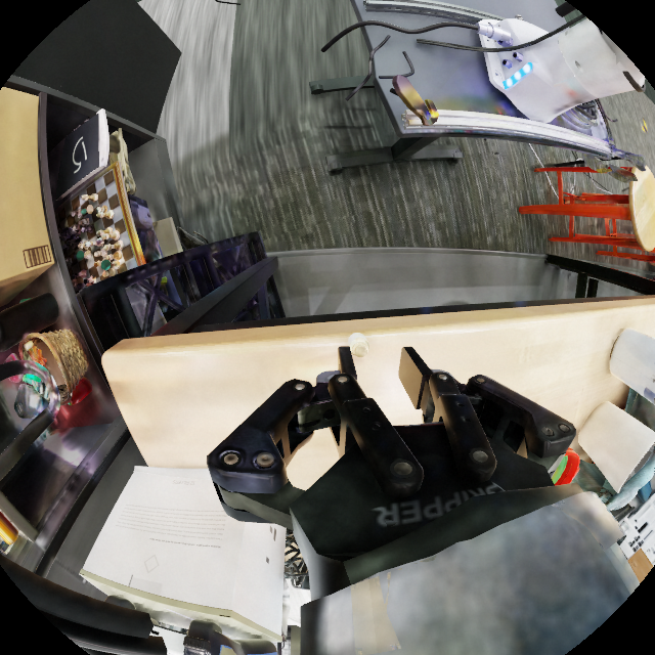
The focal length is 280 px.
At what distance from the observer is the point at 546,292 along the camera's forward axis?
48.22 inches

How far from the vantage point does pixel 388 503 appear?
0.199 ft

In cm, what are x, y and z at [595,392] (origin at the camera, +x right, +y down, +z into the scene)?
(37.3, 9.1, 25.3)

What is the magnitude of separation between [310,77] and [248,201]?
2.101 feet

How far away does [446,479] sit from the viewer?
0.219 ft

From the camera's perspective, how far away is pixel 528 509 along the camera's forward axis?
32 mm

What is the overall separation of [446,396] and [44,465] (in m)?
0.870

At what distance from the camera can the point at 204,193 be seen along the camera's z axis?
3.361 feet

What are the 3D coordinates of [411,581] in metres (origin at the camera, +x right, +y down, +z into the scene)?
(0.012, 0.035, 0.026)

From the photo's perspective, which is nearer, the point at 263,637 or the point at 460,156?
the point at 263,637

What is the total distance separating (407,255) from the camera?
115.0 centimetres

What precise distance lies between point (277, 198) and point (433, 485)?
45.93 inches

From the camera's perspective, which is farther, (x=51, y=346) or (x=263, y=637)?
(x=51, y=346)

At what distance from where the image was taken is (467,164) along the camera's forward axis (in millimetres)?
1009

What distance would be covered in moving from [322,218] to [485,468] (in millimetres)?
1138

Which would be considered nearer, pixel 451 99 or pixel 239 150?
pixel 451 99

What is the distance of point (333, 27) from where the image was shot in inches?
29.66

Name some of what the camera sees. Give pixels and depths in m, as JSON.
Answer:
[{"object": "stool", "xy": [615, 207], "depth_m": 0.541}, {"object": "white cup", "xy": [608, 433], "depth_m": 0.218}]
